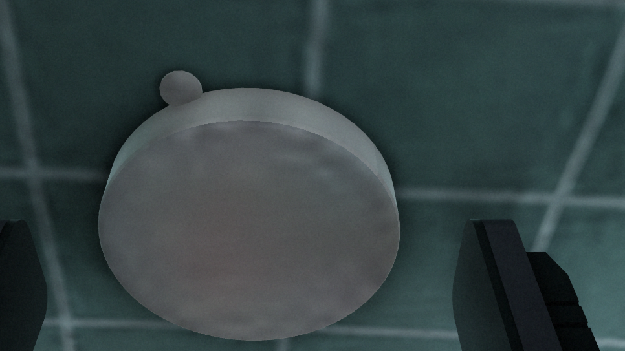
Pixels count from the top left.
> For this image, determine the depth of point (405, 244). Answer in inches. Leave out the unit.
5.5
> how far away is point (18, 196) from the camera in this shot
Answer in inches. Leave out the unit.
5.1
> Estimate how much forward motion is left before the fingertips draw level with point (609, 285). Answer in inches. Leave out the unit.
0.5
